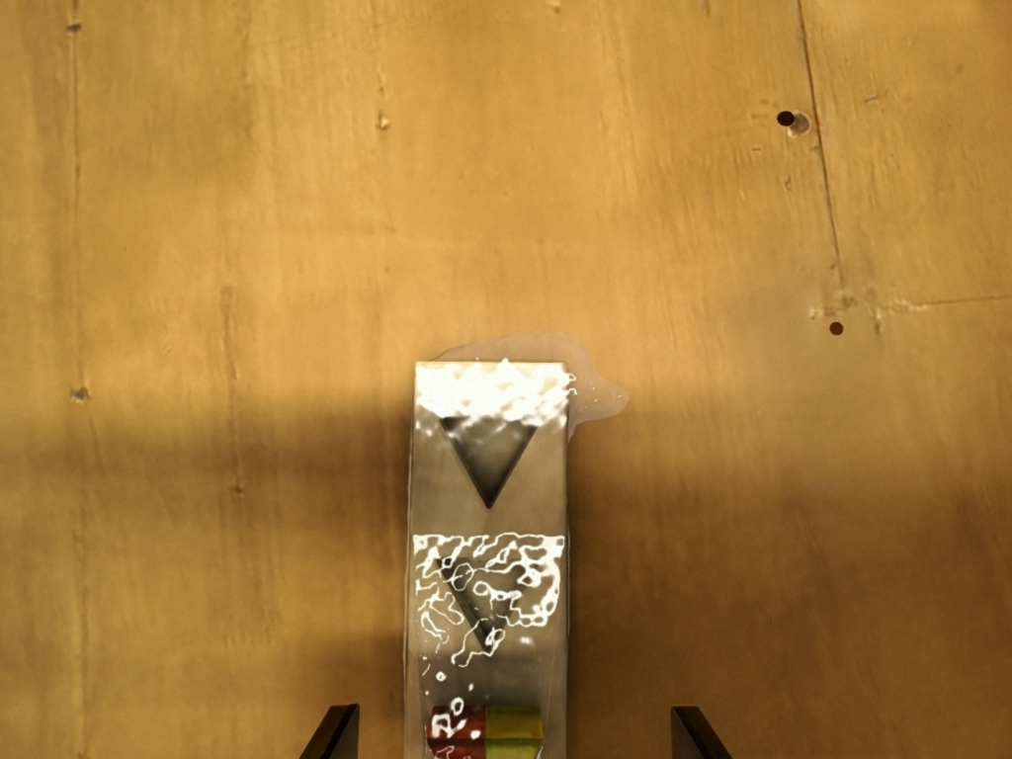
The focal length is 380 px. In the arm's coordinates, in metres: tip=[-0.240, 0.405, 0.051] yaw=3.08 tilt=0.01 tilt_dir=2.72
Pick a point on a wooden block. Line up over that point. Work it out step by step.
Wooden block: at (488, 516)
Where the gripper would land: (512, 675)
Offset right in the picture ≈ -0.008 m
Offset up in the picture ≈ 0.053 m
Picture right, in the arm's axes = (cos(yaw), sin(yaw)) = (cos(3.08), sin(3.08)) = (-0.998, 0.062)
Picture up, in the arm's axes = (-sin(yaw), cos(yaw)) = (-0.062, -0.998)
Move = offset right * picture right + offset up * picture up = -0.008 * (-0.998, 0.062) + 0.053 * (-0.062, -0.998) = (0.005, -0.053) m
New position = tip + move = (-0.240, 0.405) + (0.005, -0.053) = (-0.235, 0.352) m
Distance to move = sqrt(0.005^2 + (-0.053)^2) = 0.053 m
Already lined up (within 0.02 m)? 0.053 >= 0.02, so no
